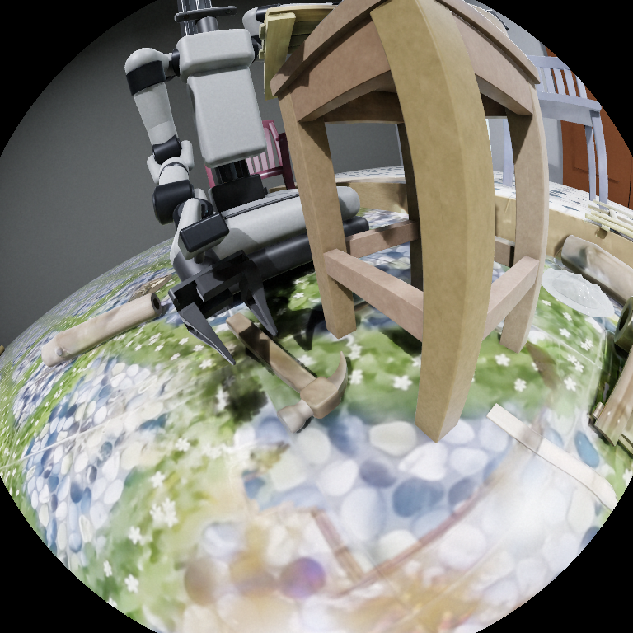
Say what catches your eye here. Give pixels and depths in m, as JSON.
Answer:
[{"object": "thin pale strip", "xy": [532, 440], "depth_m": 0.161}, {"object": "wooden branch log", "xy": [89, 335], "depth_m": 0.492}, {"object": "brown wooden low stool", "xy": [363, 70], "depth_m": 0.098}]

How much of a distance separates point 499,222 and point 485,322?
69.4 centimetres

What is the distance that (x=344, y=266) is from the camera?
0.257 metres

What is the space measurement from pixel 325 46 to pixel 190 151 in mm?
468

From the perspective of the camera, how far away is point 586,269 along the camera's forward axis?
12.07 inches

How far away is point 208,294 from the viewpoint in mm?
245

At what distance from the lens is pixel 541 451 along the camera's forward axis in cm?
14.8

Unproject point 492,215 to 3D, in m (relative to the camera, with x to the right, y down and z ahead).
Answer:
(0.102, -0.058, 0.107)

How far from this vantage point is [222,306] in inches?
11.77

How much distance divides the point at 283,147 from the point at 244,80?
0.689m

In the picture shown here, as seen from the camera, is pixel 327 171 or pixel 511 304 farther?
pixel 327 171

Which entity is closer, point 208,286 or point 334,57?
point 334,57

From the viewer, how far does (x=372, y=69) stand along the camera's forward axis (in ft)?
0.304

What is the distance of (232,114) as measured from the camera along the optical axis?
439mm

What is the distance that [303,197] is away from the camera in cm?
27.2

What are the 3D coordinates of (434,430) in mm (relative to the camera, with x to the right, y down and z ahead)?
(114, 110, 199)

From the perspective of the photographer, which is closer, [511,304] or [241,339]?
[511,304]

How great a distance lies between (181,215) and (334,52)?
0.818 feet
